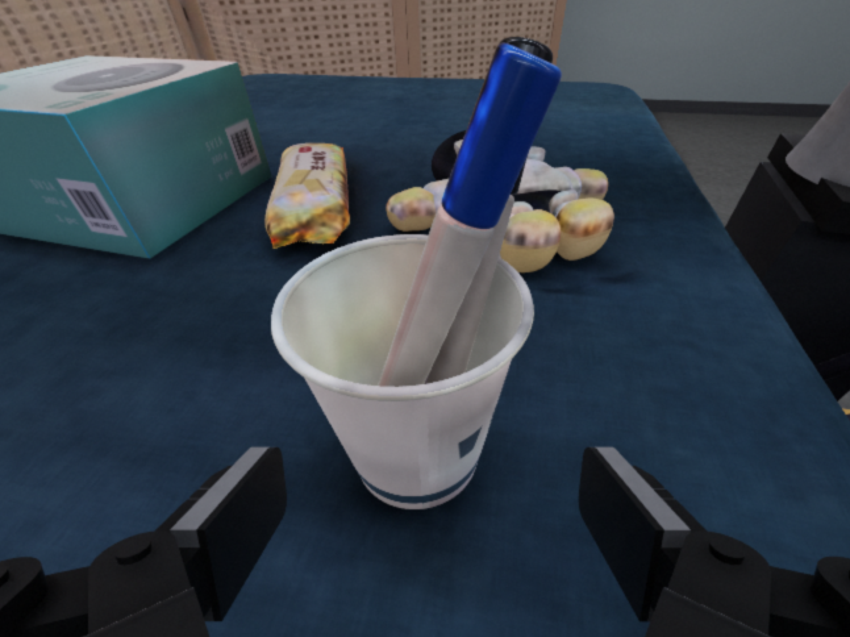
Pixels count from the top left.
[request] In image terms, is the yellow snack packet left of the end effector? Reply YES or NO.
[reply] YES
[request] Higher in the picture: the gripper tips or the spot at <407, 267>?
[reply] the spot at <407, 267>
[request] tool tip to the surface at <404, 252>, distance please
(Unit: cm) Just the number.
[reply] 7.7
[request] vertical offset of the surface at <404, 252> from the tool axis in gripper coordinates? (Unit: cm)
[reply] up by 6.2
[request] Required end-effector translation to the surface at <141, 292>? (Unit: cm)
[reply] left by 19.7, up by 3.7, forward by 16.2
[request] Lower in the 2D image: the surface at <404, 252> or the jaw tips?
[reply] the jaw tips
